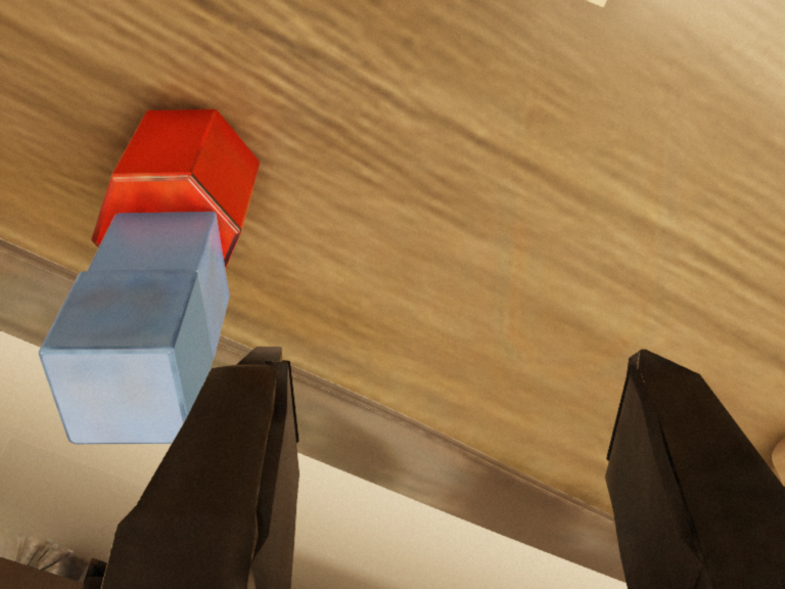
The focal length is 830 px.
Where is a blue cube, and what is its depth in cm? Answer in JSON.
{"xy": [158, 353], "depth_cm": 17.8}
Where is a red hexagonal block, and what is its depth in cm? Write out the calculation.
Location: (181, 159)
Endpoints: (115, 167), (249, 203)
Apparent size = √((249 − 115)² + (203 − 167)²) = 139 px
Actual size ≈ 3.8 cm
Depth = focal length × actual size / apparent size = 830 × 3.8 / 139 = 22.7 cm
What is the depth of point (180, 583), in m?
0.09
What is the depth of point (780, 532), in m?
0.10
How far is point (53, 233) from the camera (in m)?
0.28
